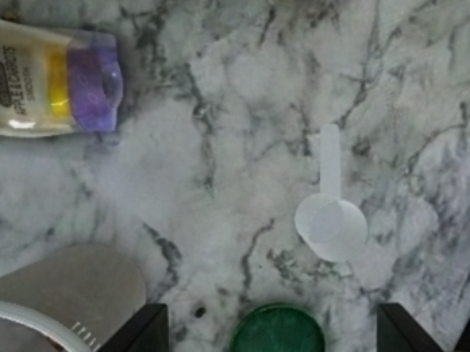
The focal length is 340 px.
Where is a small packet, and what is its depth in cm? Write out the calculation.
Pixel: (15, 62)
Opposite edges: (26, 137), (38, 27)
Size in pixels = √((38 - 26)² + (137 - 27)²) = 111 px
Real size ≈ 7.6 cm
Distance from the camera = focal length · real size / size in pixels = 340 · 7.6 / 111 = 23.3 cm
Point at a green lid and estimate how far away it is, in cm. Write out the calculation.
Pixel: (276, 349)
Opposite edges: (228, 349), (325, 349)
Size in pixels = 325 - 228 = 97 px
Real size ≈ 8.8 cm
Distance from the camera = focal length · real size / size in pixels = 340 · 8.8 / 97 = 30.8 cm
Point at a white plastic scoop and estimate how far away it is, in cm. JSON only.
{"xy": [335, 224], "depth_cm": 29.7}
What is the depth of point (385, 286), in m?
0.315
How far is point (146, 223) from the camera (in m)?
0.273
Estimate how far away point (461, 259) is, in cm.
32.5
